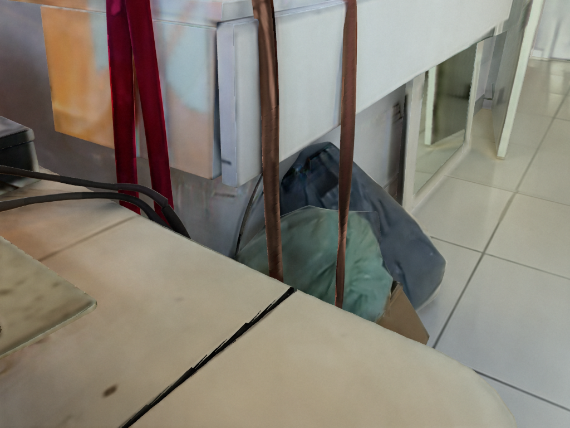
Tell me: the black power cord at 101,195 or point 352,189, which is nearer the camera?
the black power cord at 101,195
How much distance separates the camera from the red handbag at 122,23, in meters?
0.380 meters
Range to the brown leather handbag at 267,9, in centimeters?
35.7 centimeters
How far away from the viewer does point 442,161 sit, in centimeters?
190.1 centimeters
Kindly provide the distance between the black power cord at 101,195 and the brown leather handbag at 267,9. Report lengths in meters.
0.171 meters
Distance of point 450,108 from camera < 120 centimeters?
no
